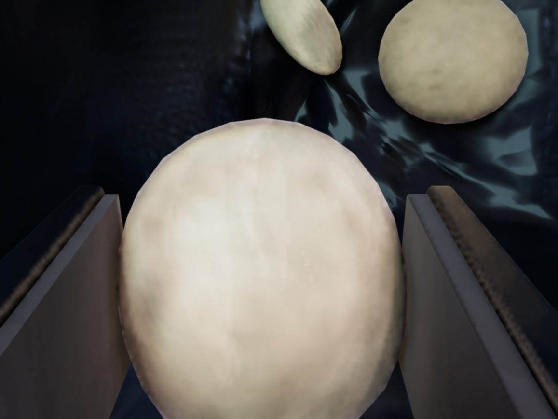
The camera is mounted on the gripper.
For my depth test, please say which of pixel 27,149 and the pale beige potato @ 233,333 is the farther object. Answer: Looks like pixel 27,149.
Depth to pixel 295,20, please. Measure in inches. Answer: Roughly 6.6 in.
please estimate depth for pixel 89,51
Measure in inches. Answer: Its depth is about 5.1 in.
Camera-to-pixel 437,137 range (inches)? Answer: Maybe 6.9 in.
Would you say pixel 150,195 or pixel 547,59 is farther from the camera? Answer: I think pixel 547,59.
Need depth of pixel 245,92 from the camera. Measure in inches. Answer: The camera is 7.0 in from pixel 245,92.
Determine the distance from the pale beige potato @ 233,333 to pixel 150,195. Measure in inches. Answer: It comes to 0.9 in.
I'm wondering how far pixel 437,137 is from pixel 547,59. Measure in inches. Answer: It comes to 1.5 in.
